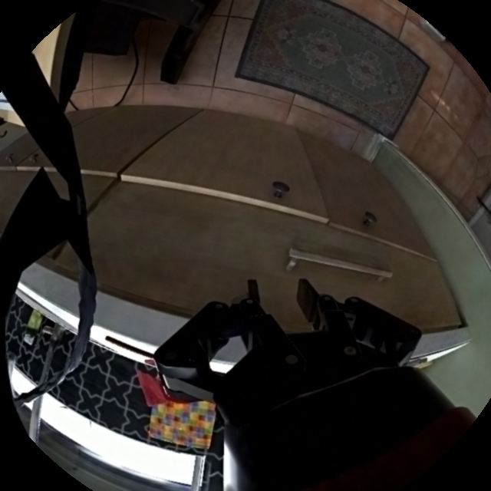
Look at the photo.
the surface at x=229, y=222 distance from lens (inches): 11.6
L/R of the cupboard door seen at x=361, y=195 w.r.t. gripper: right
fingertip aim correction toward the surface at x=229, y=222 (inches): left 1.8 and up 1.7
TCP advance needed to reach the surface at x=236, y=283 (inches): 2.3
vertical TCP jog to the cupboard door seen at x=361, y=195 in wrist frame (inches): up 4.2
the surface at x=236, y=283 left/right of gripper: left
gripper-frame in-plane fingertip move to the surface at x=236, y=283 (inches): left 1.4 and down 0.8
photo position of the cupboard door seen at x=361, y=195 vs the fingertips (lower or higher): higher
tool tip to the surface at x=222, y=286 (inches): 3.0
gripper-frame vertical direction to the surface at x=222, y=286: down
